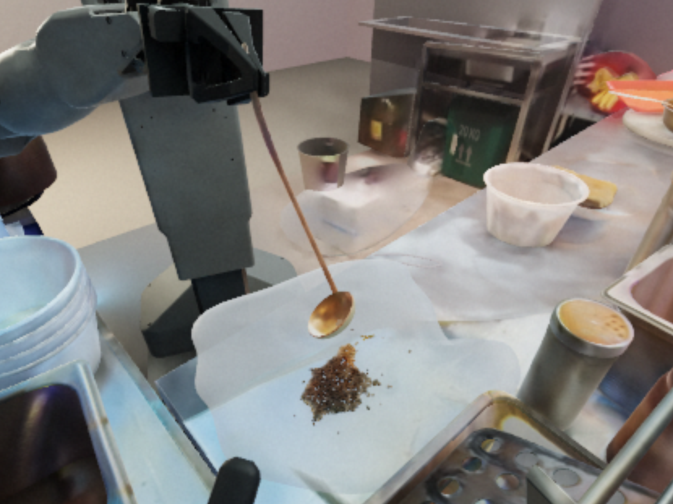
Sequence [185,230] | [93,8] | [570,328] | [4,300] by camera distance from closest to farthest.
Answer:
[570,328]
[93,8]
[4,300]
[185,230]

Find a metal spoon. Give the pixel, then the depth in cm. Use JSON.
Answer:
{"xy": [325, 323], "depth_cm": 30.6}

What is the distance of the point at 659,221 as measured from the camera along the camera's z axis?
1.806 feet

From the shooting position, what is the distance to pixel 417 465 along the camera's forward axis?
1.227 ft

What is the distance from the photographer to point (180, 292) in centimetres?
112.1

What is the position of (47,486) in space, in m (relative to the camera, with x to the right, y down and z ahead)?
(-0.260, 0.212, 0.346)

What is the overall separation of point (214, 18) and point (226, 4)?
326 millimetres

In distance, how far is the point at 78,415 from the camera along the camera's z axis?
0.340m

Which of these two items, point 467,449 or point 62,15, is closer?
point 467,449

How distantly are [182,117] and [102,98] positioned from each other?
23.5cm

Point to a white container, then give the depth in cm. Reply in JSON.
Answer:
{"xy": [518, 214], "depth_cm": 71.2}

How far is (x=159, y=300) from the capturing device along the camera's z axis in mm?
1157

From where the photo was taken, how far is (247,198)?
2.654ft

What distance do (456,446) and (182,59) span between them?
0.438 meters

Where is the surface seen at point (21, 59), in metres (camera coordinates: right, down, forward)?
(-0.373, -0.226, 0.486)

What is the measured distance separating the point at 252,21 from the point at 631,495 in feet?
1.574

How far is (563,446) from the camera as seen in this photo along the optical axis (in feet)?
1.311

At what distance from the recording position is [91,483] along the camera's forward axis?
35.0 centimetres

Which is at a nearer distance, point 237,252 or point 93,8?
point 93,8
